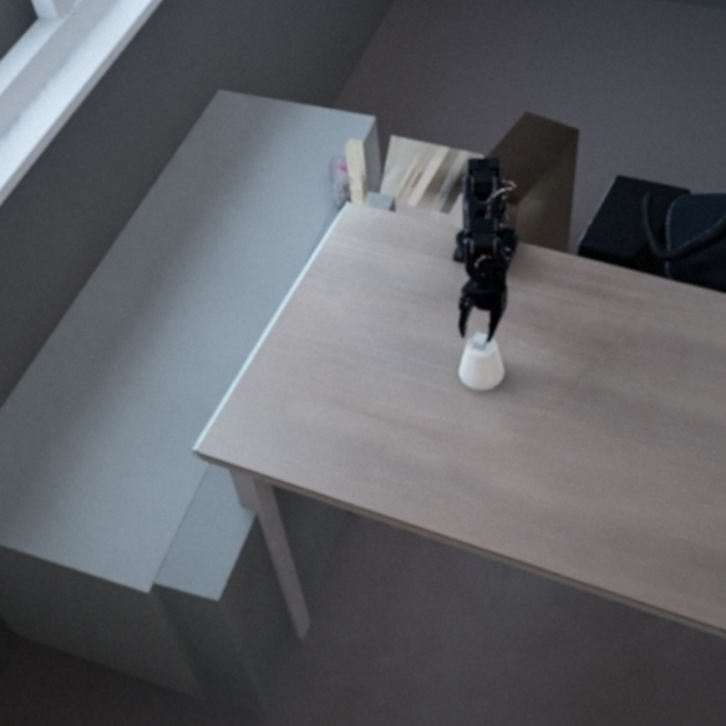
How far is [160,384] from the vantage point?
206.7 cm

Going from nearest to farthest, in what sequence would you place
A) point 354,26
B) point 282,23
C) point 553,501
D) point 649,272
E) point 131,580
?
point 553,501, point 131,580, point 649,272, point 282,23, point 354,26

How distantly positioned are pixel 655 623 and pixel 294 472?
3.246ft

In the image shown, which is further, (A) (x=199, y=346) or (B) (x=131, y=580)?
(A) (x=199, y=346)

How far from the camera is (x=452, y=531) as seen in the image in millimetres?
1594

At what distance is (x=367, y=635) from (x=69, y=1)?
1.38 m

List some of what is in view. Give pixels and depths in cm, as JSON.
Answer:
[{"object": "white container", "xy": [471, 372], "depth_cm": 173.1}]

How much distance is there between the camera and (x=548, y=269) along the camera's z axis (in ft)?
6.22

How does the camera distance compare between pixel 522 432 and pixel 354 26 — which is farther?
pixel 354 26

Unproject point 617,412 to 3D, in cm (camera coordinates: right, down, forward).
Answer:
(40.0, 7.8, 169.9)

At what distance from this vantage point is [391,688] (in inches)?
87.09

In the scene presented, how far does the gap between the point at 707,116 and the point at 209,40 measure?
60.59 inches

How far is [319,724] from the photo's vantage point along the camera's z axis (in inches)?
85.76

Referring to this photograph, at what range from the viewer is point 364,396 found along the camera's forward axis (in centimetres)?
176.0

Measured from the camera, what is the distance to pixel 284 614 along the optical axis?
2163mm

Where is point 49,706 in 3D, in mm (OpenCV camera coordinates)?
(-655, 717, 2248)

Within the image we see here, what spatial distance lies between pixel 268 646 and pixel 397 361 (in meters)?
0.68

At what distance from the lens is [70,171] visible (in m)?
2.11
